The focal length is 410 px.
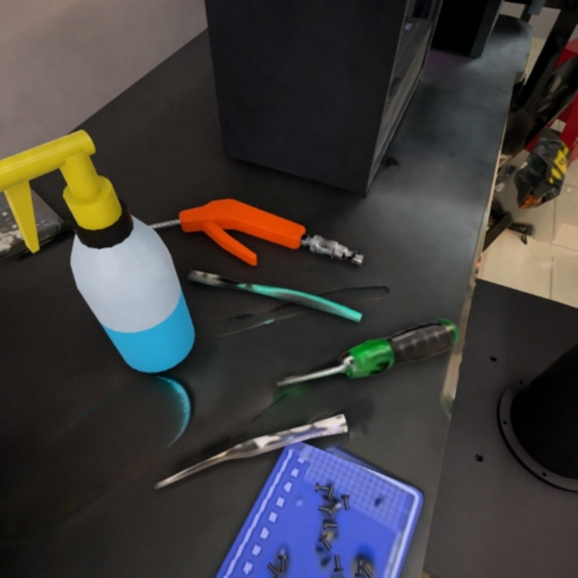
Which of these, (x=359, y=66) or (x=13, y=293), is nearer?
(x=359, y=66)

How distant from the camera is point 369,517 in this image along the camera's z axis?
1.030 ft

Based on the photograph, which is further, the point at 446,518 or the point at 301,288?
the point at 446,518

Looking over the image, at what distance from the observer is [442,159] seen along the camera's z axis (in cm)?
59.3

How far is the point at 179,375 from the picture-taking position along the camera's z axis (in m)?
0.386

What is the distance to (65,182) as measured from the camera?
1.791 ft

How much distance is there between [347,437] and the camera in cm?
35.5

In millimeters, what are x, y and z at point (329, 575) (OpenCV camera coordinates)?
(29, 203, 292)

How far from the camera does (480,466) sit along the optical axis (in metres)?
0.662

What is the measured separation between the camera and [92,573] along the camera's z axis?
0.965 ft

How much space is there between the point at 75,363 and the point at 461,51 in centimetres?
85.4

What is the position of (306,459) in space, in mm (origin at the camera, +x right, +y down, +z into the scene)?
(14, 140, 338)

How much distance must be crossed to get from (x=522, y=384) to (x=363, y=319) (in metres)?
0.479

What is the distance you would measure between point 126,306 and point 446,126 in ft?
1.868

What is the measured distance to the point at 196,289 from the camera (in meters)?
0.446

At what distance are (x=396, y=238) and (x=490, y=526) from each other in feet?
1.515

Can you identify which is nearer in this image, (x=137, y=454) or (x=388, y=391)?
(x=137, y=454)
